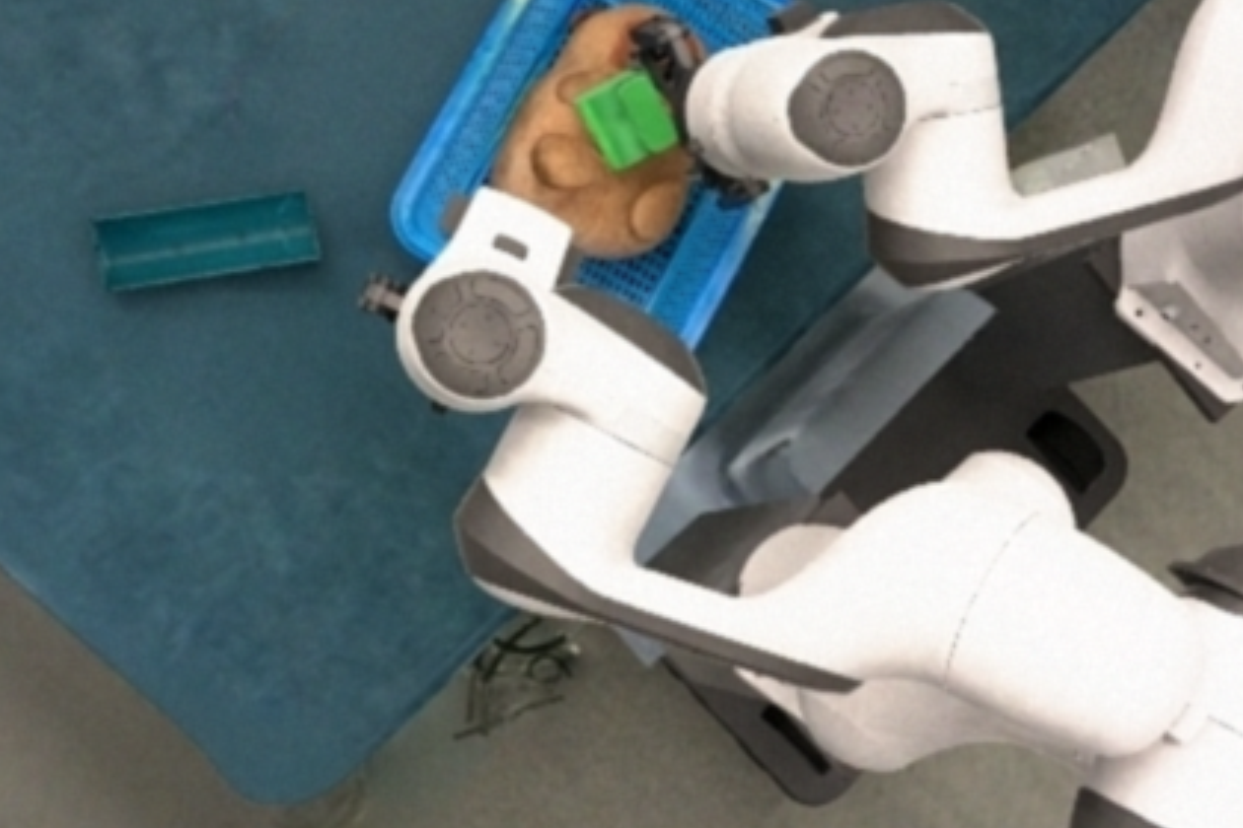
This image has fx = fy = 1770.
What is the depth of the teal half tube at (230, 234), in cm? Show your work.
Actual size ≈ 17.2 cm
Edges: (97, 255), (313, 222)
Size in the image = √((313 − 97)² + (255 − 222)²) = 219 px
Distance from the camera = focal length × actual size ÷ size in the image = 1770 × 17.2 ÷ 219 = 139.0 cm
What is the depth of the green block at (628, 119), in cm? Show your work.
Actual size ≈ 6.7 cm
Edges: (607, 80), (647, 155)
Size in the image = √((647 − 607)² + (155 − 80)²) = 85 px
Distance from the camera = focal length × actual size ÷ size in the image = 1770 × 6.7 ÷ 85 = 139.5 cm
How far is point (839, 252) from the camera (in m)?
1.622
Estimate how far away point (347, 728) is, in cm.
148.9
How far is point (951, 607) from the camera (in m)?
0.905
